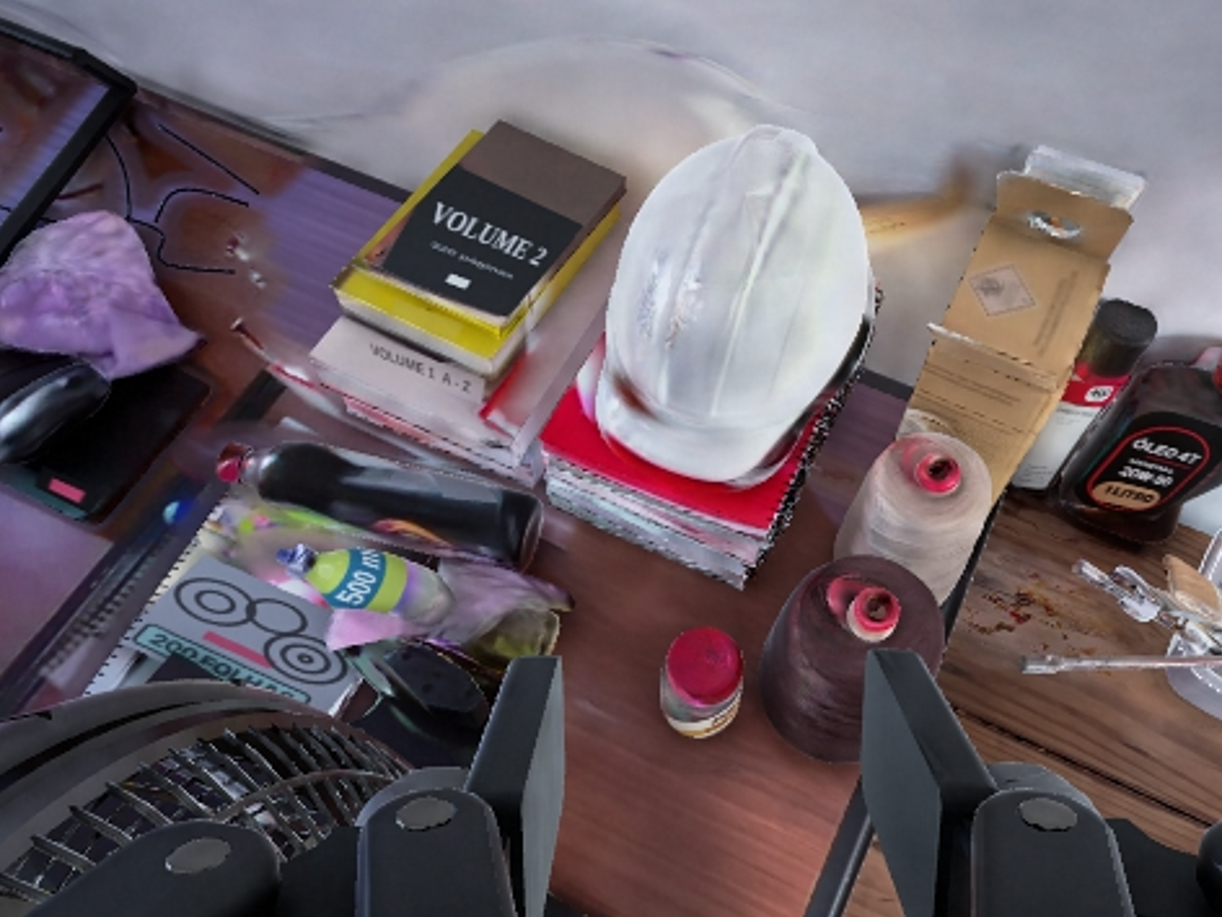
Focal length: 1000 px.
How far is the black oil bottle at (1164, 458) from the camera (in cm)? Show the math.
True size ≈ 11.3 cm
Opposite edges: (1105, 416), (1210, 491)
Apparent size = √((1210 - 1105)² + (491 - 416)²) = 129 px
Depth = focal length · true size / apparent size = 1000 · 11.3 / 129 = 87.6 cm
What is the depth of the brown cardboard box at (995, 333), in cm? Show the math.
True size ≈ 10.1 cm
Opposite edges: (945, 313), (1073, 365)
Apparent size = √((1073 - 945)² + (365 - 313)²) = 138 px
Depth = focal length · true size / apparent size = 1000 · 10.1 / 138 = 73.2 cm
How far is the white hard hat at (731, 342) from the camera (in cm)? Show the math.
True size ≈ 27.4 cm
Opposite edges: (693, 489), (789, 129)
Apparent size = √((789 - 693)² + (489 - 129)²) = 373 px
Depth = focal length · true size / apparent size = 1000 · 27.4 / 373 = 73.5 cm
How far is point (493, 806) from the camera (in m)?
0.10
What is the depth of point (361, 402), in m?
0.93
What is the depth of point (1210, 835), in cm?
8.8
